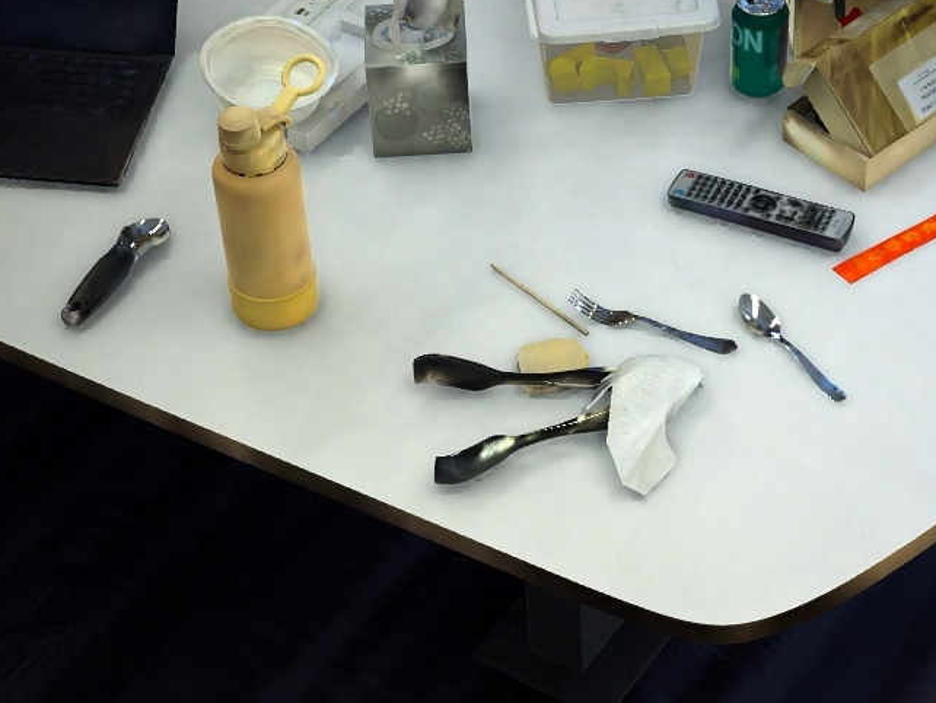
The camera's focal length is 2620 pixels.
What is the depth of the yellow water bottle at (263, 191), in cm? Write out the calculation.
True size ≈ 9.0 cm
Edges: (214, 190), (304, 193)
Apparent size = √((304 - 214)² + (193 - 190)²) = 90 px
Distance = focal length × true size / apparent size = 2620 × 9.0 / 90 = 262.0 cm
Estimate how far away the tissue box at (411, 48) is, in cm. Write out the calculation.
True size ≈ 11.0 cm
Edges: (364, 52), (466, 45)
Apparent size = √((466 - 364)² + (52 - 45)²) = 102 px
Distance = focal length × true size / apparent size = 2620 × 11.0 / 102 = 282.5 cm
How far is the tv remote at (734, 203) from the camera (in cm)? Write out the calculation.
True size ≈ 20.9 cm
Edges: (669, 186), (851, 234)
Apparent size = √((851 - 669)² + (234 - 186)²) = 188 px
Distance = focal length × true size / apparent size = 2620 × 20.9 / 188 = 291.3 cm
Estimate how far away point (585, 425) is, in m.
2.59
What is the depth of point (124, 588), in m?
3.47
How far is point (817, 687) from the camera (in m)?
3.32
